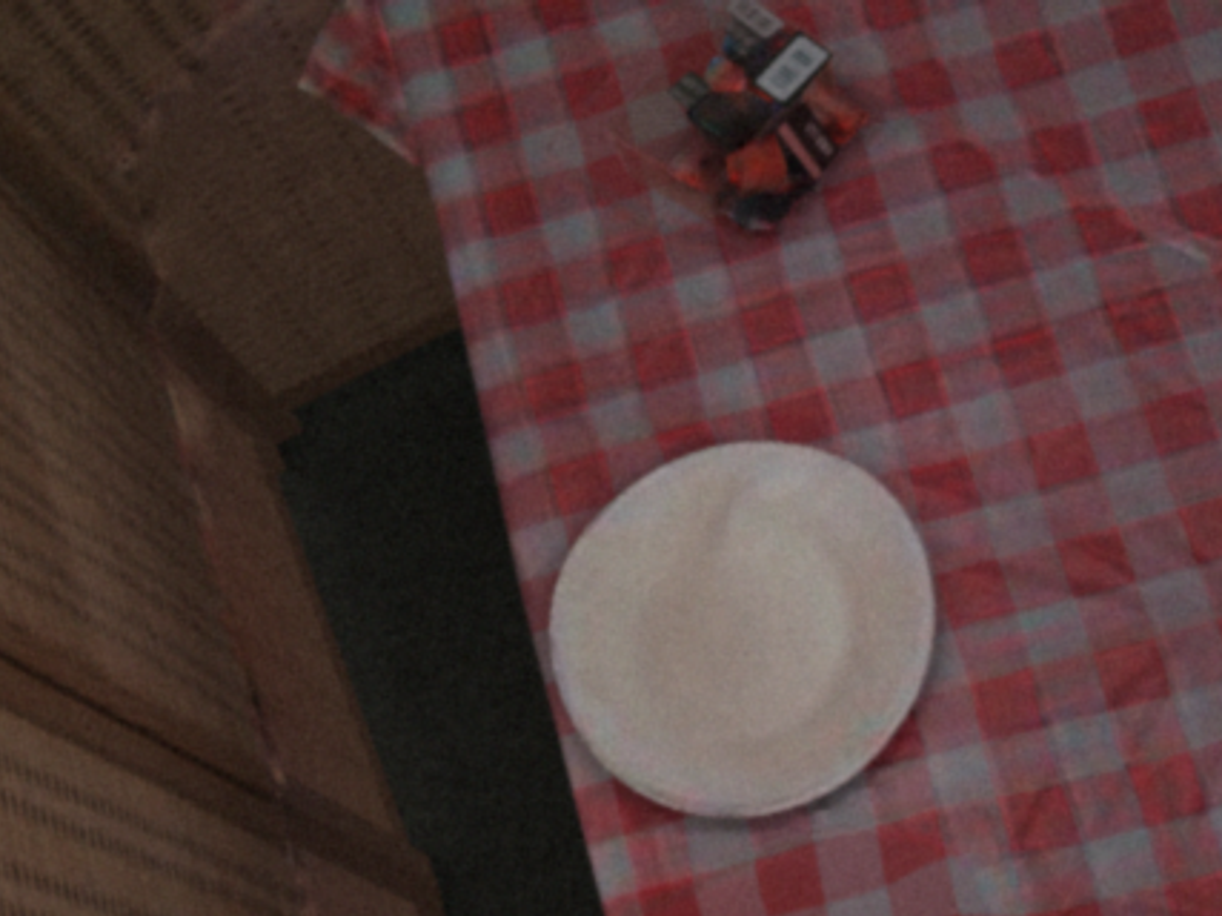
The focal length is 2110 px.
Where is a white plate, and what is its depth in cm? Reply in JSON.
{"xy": [708, 582], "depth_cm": 113.4}
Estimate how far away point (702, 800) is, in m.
1.08
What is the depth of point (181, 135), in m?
1.63
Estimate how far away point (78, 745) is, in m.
1.23
